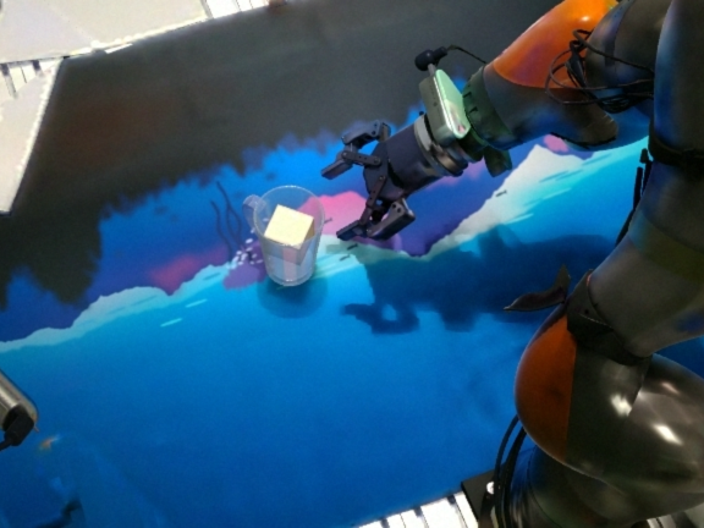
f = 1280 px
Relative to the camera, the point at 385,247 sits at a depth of 1.76 meters.
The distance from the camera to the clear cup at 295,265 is 1.66 meters.
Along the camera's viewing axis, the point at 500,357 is 1.68 meters out.
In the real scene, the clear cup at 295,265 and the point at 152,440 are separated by 0.29 meters, point to point.
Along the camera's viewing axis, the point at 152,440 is 1.61 meters out.
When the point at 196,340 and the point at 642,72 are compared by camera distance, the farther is the point at 196,340.
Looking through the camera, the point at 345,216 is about 1.78 meters away.
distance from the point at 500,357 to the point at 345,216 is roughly 0.29 meters
